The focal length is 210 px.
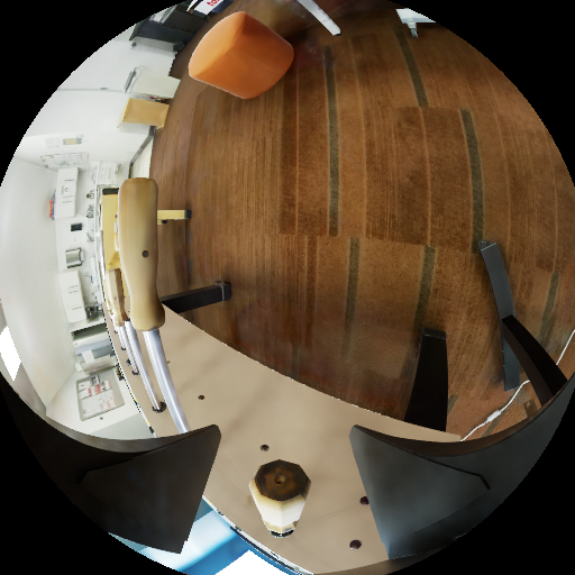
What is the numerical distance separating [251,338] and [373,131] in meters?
1.380

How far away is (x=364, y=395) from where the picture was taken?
0.934 metres

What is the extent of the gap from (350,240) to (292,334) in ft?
1.964

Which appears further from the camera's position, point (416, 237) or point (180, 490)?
point (416, 237)

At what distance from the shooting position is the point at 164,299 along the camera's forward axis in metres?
1.072

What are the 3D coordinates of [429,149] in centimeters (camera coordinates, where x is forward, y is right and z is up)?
(54.5, 53.9, 52.2)

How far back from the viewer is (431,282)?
2.188 feet

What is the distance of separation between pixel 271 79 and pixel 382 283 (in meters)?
1.296

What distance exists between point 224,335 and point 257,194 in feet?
3.582

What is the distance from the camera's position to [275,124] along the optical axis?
92.3 centimetres

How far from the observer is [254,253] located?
47.45 inches

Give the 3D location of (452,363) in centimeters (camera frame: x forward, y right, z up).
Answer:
(64.5, 68.5, -31.6)

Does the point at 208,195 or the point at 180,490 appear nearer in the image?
the point at 180,490

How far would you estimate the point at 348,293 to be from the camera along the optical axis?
89.8 centimetres

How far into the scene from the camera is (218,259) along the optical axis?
144.5 centimetres

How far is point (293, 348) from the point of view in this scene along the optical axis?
3.823 ft
